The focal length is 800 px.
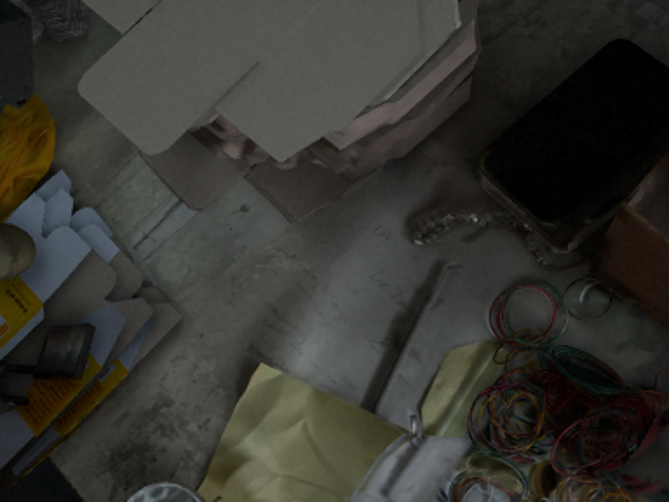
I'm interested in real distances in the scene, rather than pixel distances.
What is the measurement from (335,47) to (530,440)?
29.9 cm

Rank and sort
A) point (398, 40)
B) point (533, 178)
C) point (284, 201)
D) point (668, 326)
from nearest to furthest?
point (398, 40) → point (668, 326) → point (533, 178) → point (284, 201)

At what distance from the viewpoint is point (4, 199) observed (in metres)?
0.717

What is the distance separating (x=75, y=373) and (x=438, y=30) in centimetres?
37.0

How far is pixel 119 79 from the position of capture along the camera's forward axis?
563mm

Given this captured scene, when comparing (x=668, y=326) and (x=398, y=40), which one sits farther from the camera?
(x=668, y=326)

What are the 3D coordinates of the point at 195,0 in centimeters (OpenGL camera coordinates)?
(-10.1, 18.3, -57.8)

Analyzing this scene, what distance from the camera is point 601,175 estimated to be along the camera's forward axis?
0.594 metres

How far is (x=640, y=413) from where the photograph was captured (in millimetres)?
539

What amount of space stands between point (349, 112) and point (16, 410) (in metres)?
0.358

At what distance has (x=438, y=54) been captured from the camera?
0.571 m

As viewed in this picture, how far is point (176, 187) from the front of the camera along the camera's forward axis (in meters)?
0.693

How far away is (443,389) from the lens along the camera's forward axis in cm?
58.2

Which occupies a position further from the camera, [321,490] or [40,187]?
[40,187]

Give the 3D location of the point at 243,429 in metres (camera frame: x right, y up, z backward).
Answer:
(-0.069, -0.134, -0.595)

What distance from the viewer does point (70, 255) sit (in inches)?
26.31

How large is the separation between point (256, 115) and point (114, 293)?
0.222m
